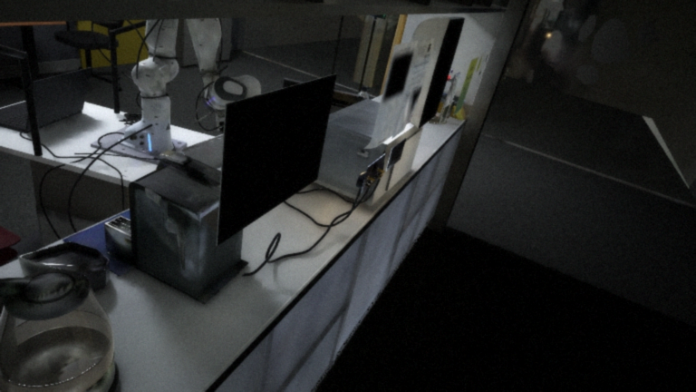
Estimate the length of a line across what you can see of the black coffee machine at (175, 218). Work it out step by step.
Real size ≈ 30.1 cm
Endpoints: (128, 193), (240, 252)
Apparent size = sqrt((240 - 128)^2 + (252 - 193)^2) = 127 px
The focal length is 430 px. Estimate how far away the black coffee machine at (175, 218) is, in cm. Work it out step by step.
Distance = focal length * real size / apparent size = 430 * 30.1 / 127 = 101.9 cm
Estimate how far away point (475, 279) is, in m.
2.847
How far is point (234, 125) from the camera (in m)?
0.592
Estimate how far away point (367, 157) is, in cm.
145.2
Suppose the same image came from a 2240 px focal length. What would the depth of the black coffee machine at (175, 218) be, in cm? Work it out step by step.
Distance = focal length * real size / apparent size = 2240 * 30.1 / 127 = 530.9 cm
